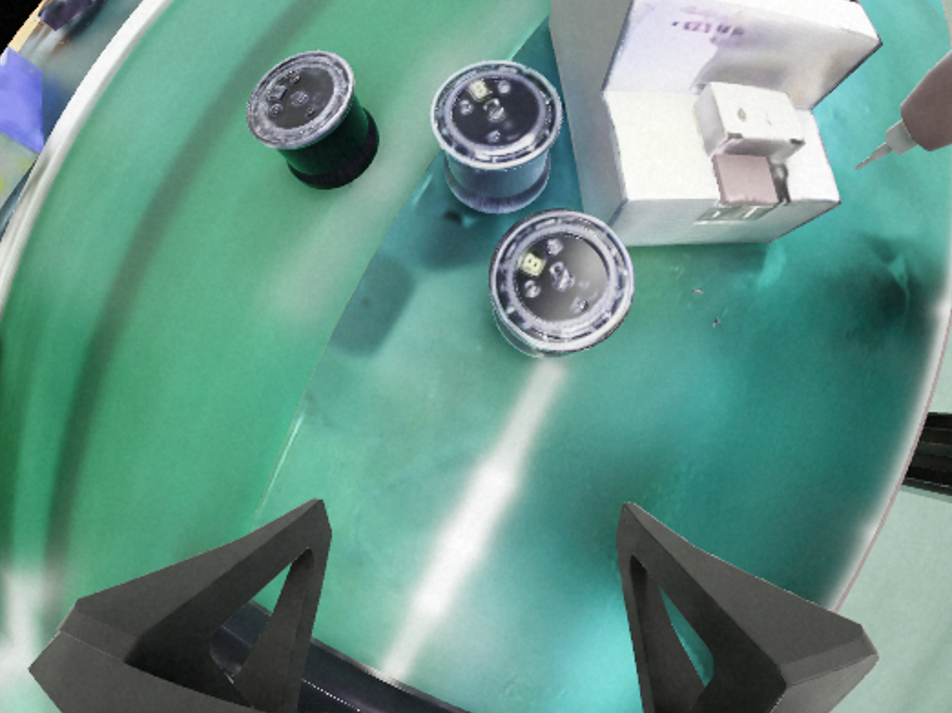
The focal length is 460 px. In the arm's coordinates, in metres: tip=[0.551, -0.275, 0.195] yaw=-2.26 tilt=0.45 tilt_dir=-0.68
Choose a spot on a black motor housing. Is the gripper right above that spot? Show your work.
Black motor housing: at (298, 103)
Going straight down, the gripper lands at: (487, 444)
Offset right in the image ≈ -0.114 m
Offset up in the image ≈ 0.203 m
Image right, in the arm's axes = (cos(yaw), sin(yaw)) = (cos(-2.26), sin(-2.26)) = (-0.636, -0.772)
Image up, in the arm's axes = (-sin(yaw), cos(yaw)) = (0.772, -0.636)
Move = offset right · image right + offset up · image up = -0.114 · (-0.636, -0.772) + 0.203 · (0.772, -0.636) = (0.229, -0.041) m
New position = tip + move = (0.551, -0.275) + (0.229, -0.041) = (0.780, -0.316) m
Length of the move = √(0.229² + (-0.041)²) = 0.233 m
Lined up (within 0.02 m)? 0.233 ≥ 0.02, so no
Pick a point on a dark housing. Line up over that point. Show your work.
Dark housing: at (518, 104)
Going straight down, the gripper lands at: (487, 444)
Offset right in the image ≈ 0.017 m
Offset up in the image ≈ 0.189 m
Image right, in the arm's axes = (cos(yaw), sin(yaw)) = (cos(-2.26), sin(-2.26)) = (-0.636, -0.772)
Image up, in the arm's axes = (-sin(yaw), cos(yaw)) = (0.772, -0.636)
Move = offset right · image right + offset up · image up = 0.017 · (-0.636, -0.772) + 0.189 · (0.772, -0.636) = (0.135, -0.133) m
New position = tip + move = (0.551, -0.275) + (0.135, -0.133) = (0.686, -0.408) m
Length of the move = √(0.135² + (-0.133)²) = 0.190 m
Lined up to begin with (within 0.02 m)? 0.190 ≥ 0.02, so no
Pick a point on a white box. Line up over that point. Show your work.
White box: at (708, 123)
Going straight down, the gripper lands at: (487, 444)
Offset right in the image ≈ 0.112 m
Offset up in the image ≈ 0.166 m
Image right, in the arm's axes = (cos(yaw), sin(yaw)) = (cos(-2.26), sin(-2.26)) = (-0.636, -0.772)
Image up, in the arm's axes = (-sin(yaw), cos(yaw)) = (0.772, -0.636)
Move = offset right · image right + offset up · image up = 0.112 · (-0.636, -0.772) + 0.166 · (0.772, -0.636) = (0.057, -0.192) m
New position = tip + move = (0.551, -0.275) + (0.057, -0.192) = (0.608, -0.467) m
Length of the move = √(0.057² + (-0.192)²) = 0.200 m
Lined up to begin with (within 0.02 m)? 0.200 ≥ 0.02, so no
